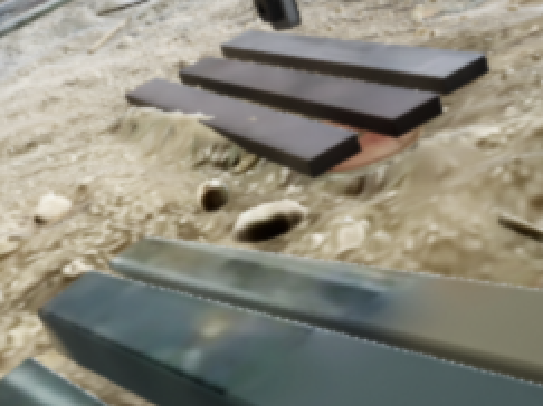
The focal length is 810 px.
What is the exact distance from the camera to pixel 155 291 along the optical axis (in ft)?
0.847

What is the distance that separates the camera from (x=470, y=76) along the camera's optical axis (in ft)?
1.226

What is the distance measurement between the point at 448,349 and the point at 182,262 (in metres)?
0.103

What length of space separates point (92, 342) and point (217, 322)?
0.043 metres

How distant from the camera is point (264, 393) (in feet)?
0.649

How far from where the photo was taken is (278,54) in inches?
18.90

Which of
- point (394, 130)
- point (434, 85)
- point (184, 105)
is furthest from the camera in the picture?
point (184, 105)

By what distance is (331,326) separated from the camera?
22.2cm

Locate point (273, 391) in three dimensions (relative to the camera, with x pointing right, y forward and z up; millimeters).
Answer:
(0, 198, -45)

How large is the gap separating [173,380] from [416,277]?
0.070 m

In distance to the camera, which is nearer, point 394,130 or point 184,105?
point 394,130

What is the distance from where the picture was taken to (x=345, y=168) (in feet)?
1.109

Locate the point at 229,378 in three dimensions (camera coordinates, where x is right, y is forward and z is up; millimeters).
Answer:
(-11, 207, -44)

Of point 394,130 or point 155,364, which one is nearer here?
point 155,364

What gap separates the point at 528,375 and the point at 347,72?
0.263 m

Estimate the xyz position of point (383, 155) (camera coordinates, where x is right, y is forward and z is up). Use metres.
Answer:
(0.043, 0.336, 0.019)

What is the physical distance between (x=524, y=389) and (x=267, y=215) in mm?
141

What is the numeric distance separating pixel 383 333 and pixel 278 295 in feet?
0.123

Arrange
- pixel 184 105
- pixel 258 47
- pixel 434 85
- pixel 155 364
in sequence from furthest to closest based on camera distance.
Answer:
pixel 258 47, pixel 184 105, pixel 434 85, pixel 155 364

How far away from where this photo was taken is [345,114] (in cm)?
36.7

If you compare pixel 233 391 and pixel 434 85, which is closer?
pixel 233 391

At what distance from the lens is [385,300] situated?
8.64 inches

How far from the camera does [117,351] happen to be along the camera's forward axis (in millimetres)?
236
